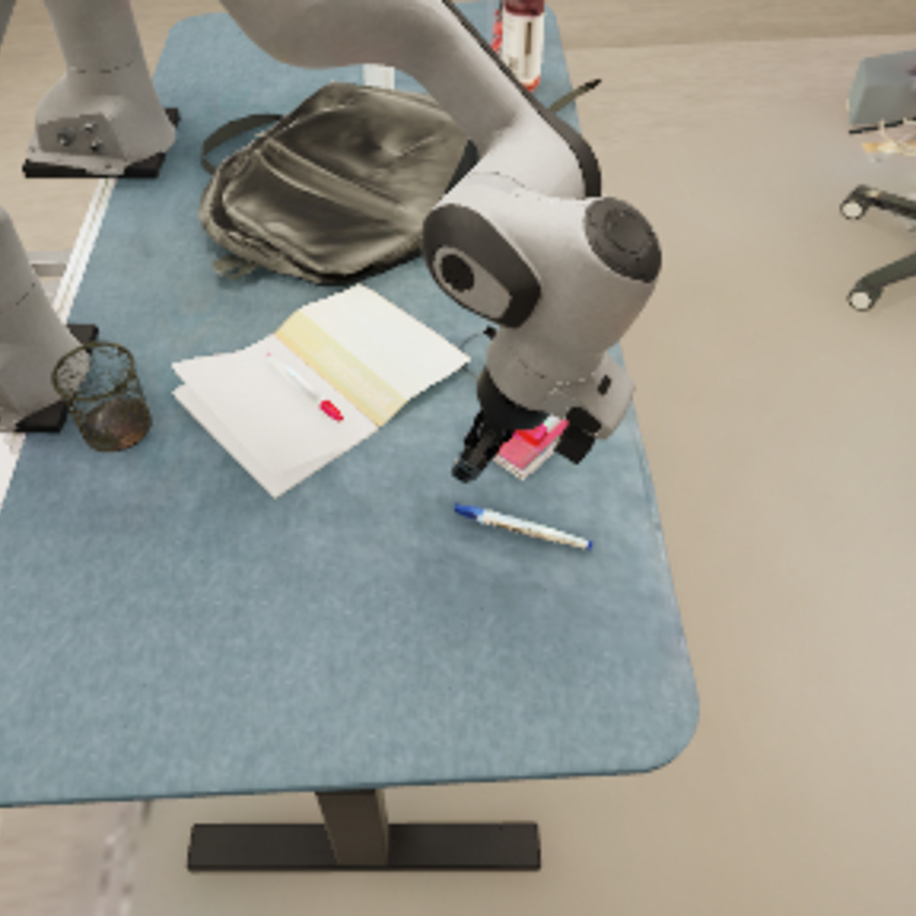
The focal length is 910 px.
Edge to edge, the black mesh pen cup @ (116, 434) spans 3.3 inches.
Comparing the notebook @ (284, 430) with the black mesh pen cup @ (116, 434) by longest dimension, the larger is the notebook.
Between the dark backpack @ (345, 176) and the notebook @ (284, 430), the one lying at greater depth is the dark backpack.
